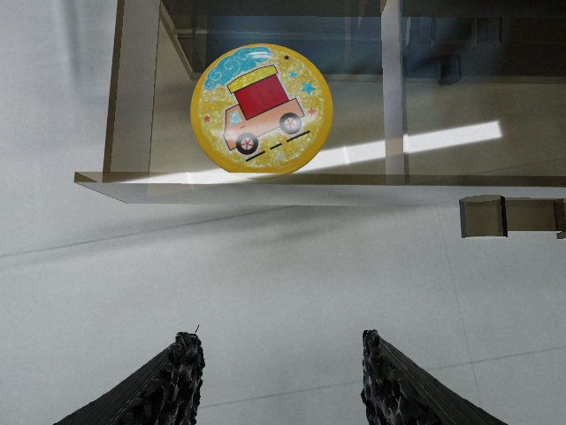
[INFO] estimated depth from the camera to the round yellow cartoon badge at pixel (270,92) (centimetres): 10.4
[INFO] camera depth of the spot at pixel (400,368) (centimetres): 7.6
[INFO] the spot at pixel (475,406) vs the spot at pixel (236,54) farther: spot at pixel (236,54)
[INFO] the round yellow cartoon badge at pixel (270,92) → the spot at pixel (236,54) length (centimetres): 1.7
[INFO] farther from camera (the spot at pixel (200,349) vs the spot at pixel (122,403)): spot at pixel (200,349)
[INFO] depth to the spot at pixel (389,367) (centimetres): 8.0
